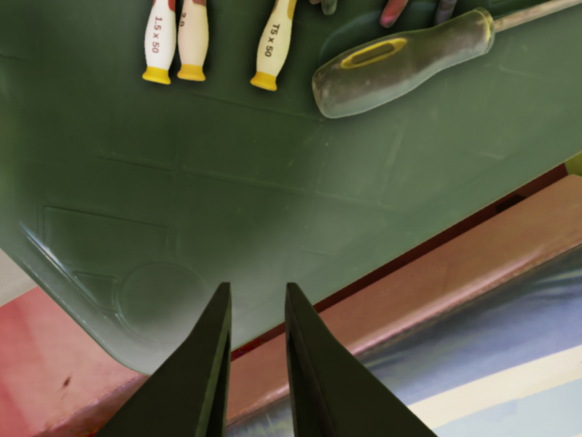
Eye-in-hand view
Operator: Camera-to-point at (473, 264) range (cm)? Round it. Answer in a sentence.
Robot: It's 79 cm away.
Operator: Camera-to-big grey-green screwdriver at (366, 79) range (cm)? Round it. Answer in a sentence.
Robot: It's 19 cm away.
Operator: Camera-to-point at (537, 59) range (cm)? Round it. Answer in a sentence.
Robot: It's 23 cm away.
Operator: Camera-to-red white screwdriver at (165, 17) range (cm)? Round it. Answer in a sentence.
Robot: It's 19 cm away.
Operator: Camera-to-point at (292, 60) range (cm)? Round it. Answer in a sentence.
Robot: It's 22 cm away.
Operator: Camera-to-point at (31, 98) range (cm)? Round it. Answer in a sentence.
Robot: It's 20 cm away.
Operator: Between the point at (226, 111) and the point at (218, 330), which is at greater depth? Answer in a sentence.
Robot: It would be the point at (226, 111).
